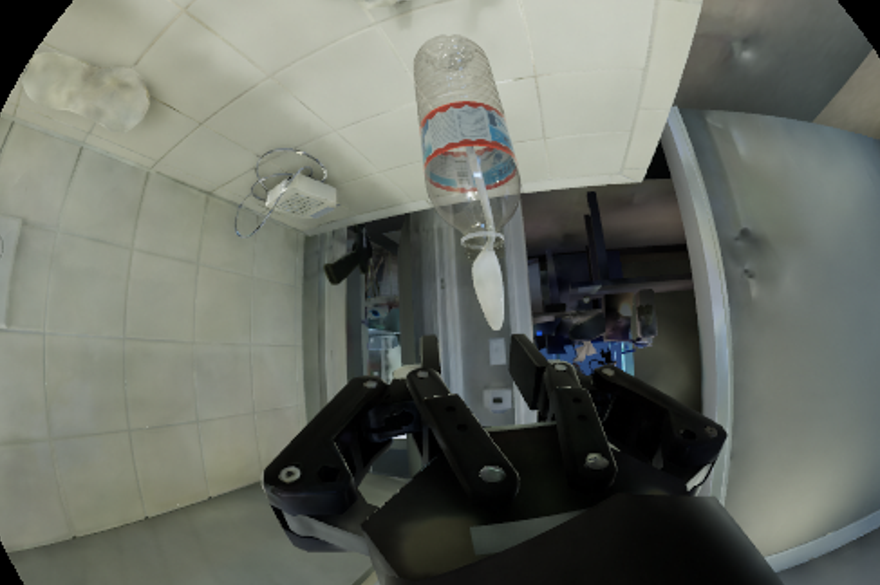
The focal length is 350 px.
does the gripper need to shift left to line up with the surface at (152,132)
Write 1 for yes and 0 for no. 1
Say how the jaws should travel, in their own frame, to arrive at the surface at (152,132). left: 32.7 cm, then up: 19.1 cm, then forward: 18.2 cm
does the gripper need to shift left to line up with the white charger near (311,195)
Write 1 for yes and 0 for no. 1
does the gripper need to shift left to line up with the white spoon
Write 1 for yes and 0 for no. 0
